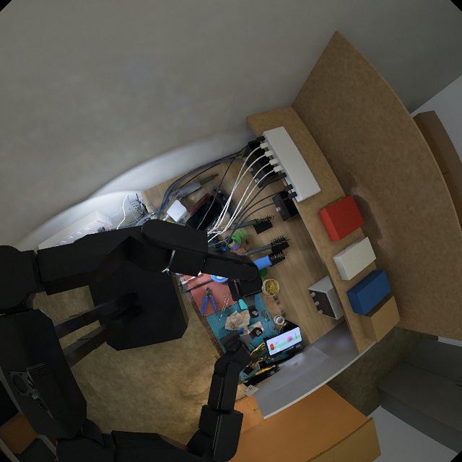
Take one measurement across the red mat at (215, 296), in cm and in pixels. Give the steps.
Real span ≈ 11.7 cm
Endpoints: (212, 281), (219, 310)
Apparent span = √((219 − 212)² + (310 − 281)²) = 30 px
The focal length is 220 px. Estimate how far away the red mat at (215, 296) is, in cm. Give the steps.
Depth = focal length × real span / apparent span = 220 × 11.7 / 30 = 85.8 cm
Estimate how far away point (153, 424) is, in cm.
134.5
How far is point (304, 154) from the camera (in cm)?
66.4
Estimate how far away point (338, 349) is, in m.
0.69
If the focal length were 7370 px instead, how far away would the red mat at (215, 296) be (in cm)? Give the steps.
Depth = focal length × real span / apparent span = 7370 × 11.7 / 30 = 2874.3 cm
